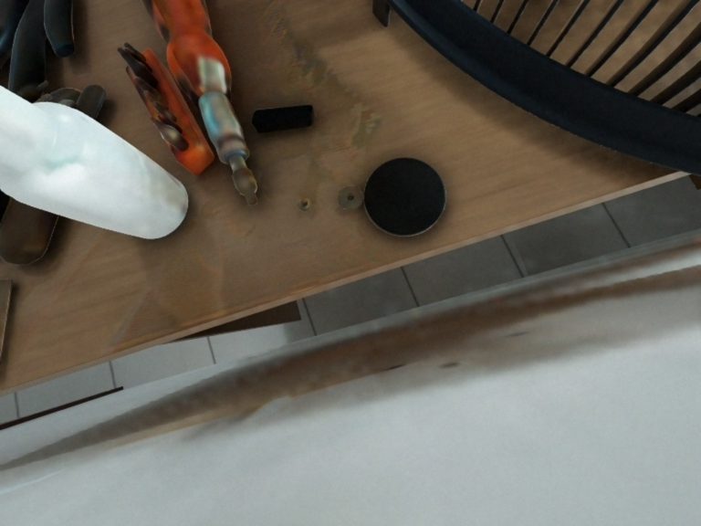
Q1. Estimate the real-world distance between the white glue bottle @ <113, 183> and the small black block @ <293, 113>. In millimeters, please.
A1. Straight line: 84 mm.

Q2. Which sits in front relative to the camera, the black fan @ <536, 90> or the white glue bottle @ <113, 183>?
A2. The white glue bottle sits closer.

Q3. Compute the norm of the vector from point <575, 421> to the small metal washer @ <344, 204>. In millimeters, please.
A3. Estimated: 112 mm.

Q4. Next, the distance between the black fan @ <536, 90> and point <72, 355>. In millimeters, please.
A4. Somewhere around 254 mm.

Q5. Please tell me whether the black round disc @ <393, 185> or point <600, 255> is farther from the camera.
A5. Point <600, 255> is further away.

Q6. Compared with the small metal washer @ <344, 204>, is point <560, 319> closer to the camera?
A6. No

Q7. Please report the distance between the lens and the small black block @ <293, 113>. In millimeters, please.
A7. 138 mm, roughly.

